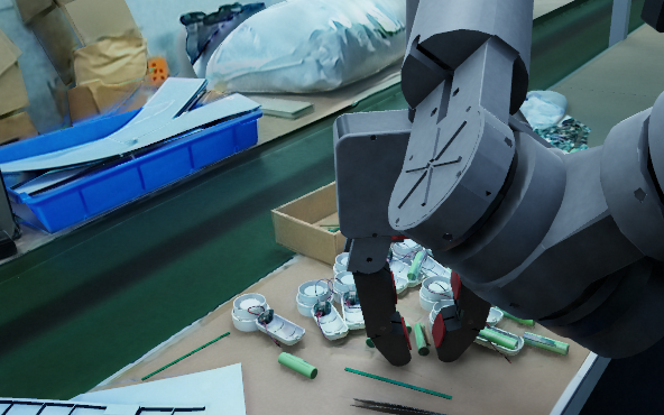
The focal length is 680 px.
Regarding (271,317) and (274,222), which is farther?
(274,222)

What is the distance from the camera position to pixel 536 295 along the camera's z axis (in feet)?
1.07

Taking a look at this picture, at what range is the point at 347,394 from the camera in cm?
73.2

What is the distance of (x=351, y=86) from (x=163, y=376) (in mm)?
1254

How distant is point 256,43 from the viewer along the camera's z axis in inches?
74.05

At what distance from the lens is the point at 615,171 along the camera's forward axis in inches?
10.88

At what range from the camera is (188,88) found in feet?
5.42

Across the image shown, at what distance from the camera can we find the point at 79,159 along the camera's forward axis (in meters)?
1.35

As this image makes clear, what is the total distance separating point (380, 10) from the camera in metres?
2.05

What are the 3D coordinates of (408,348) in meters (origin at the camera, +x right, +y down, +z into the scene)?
(0.084, 0.155, 0.751)

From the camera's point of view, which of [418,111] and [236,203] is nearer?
[418,111]

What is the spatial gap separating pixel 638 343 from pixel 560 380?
1.339ft

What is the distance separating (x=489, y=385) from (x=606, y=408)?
3.582 feet

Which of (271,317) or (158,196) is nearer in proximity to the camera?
(271,317)

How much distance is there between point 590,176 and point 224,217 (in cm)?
98.5

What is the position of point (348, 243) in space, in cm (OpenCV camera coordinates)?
(1.7, 3.8, 70.4)

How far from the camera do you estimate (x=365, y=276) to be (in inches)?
27.05

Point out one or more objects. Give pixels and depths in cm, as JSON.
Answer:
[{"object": "metal tweezers", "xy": [399, 408], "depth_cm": 69.5}, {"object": "green battery", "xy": [420, 337], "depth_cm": 79.4}, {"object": "fan", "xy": [331, 322], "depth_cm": 84.1}, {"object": "blue plastic bin", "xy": [90, 172], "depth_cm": 122.4}]
